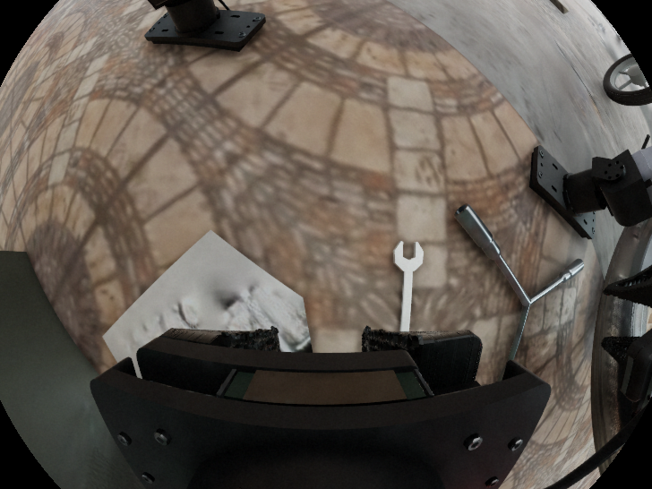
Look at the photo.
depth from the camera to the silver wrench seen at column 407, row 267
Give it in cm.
About 23.8 centimetres.
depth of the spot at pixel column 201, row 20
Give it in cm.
About 20.2 centimetres.
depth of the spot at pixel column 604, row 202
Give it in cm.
About 18.4 centimetres.
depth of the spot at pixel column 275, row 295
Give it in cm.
About 23.1 centimetres.
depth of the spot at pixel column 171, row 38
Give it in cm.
About 22.2 centimetres.
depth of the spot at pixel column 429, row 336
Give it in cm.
About 6.1 centimetres.
